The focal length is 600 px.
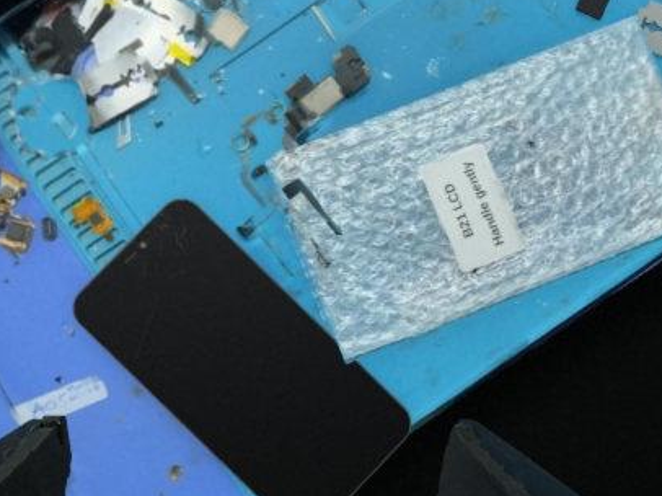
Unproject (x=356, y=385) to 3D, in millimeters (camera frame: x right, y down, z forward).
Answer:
(10, 59, 260)

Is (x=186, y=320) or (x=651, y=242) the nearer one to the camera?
(x=186, y=320)

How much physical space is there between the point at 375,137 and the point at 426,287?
6.8 cm

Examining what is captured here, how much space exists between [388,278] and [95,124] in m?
0.142

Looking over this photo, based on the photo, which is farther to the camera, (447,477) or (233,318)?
(233,318)

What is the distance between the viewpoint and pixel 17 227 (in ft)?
0.824

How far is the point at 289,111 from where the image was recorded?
263mm

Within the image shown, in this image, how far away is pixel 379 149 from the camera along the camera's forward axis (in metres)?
0.262

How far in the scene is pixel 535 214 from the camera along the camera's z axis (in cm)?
26.8

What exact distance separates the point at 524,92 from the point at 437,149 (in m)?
0.045

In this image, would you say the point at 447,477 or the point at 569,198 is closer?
the point at 447,477

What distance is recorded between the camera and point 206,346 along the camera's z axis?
253mm

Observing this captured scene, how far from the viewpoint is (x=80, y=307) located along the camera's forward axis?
0.814 feet

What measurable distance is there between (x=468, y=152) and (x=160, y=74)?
0.137 m

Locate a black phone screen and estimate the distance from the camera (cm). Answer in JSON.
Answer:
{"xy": [180, 327], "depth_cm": 25.2}

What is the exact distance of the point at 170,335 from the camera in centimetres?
25.2

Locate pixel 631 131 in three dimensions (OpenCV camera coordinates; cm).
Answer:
(12.9, -5.0, 27.4)

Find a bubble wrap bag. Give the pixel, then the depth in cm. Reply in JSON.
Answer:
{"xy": [421, 188], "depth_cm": 26.4}

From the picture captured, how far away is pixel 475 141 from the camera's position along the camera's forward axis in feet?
0.876
